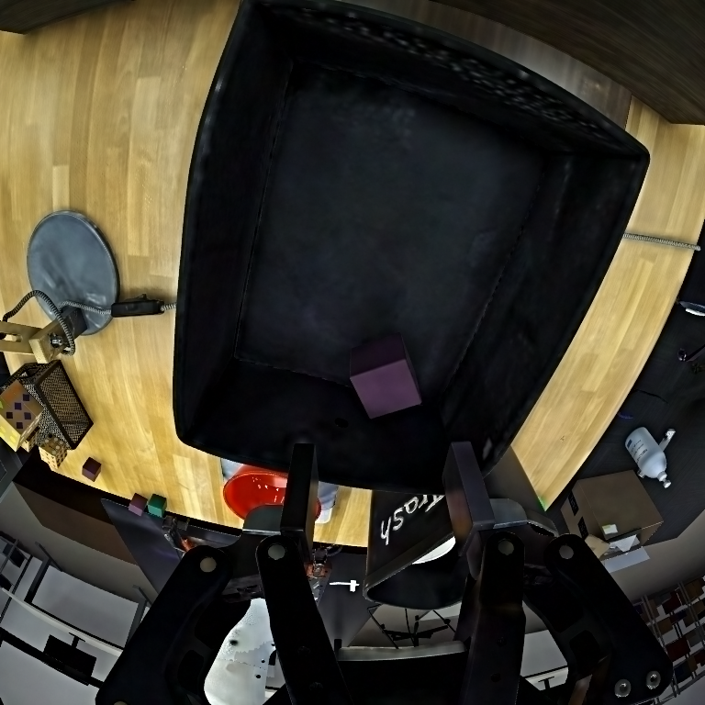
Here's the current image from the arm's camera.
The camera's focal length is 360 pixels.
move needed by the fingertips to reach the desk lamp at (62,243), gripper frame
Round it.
32cm left, 6cm up, 21cm forward
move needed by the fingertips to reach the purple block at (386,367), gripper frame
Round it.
0cm right, 2cm up, 3cm forward
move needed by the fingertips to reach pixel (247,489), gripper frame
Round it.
14cm left, 25cm down, 18cm forward
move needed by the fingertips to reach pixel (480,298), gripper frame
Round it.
5cm right, 4cm up, 6cm forward
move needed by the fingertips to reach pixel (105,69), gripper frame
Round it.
25cm left, 23cm up, 22cm forward
